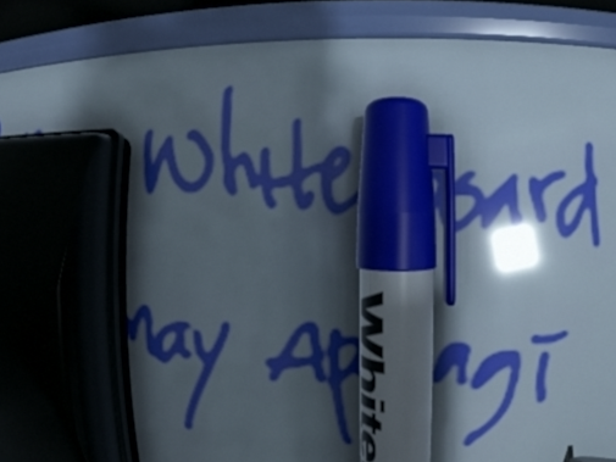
Range to the white marker @ x=410, y=307?
approximately 9.4 cm

How far is the point at x=538, y=7 from the black eraser @ x=25, y=390?
approximately 16.5 cm

How much distance lies between the point at x=531, y=51 and the white marker @ x=410, y=307, point to point?
approximately 7.5 cm

How far into the scene is the black eraser @ x=25, y=390, counting from the camera?
approximately 10.0 cm

Give the depth of the point at x=451, y=73 relative to the camera.
approximately 11.3 cm

Quick one: depth of the point at x=531, y=51?
approximately 10.9 cm

I'd like the distance from the camera to the point at x=538, y=7.
approximately 10.8 cm

camera to the point at x=249, y=103 distance pls
approximately 12.1 cm

